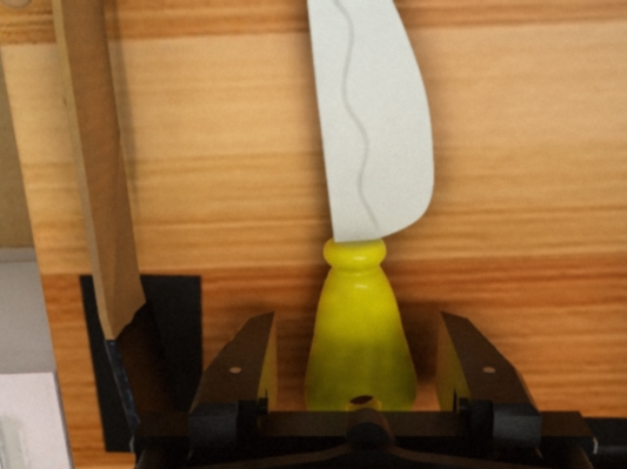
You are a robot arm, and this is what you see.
What is the vertical displacement of the surface at x=119, y=133 from the gripper axis in the end effector's frame?
(A) down 6.1 centimetres
(B) up 6.1 centimetres
=> B
Am I to the right of the surface at x=119, y=133, meaning I should slide left?
(A) Yes
(B) No
=> A
Say the depth of the surface at x=119, y=133.
(A) 38.1 centimetres
(B) 19.1 centimetres
(C) 26.9 centimetres
=> B
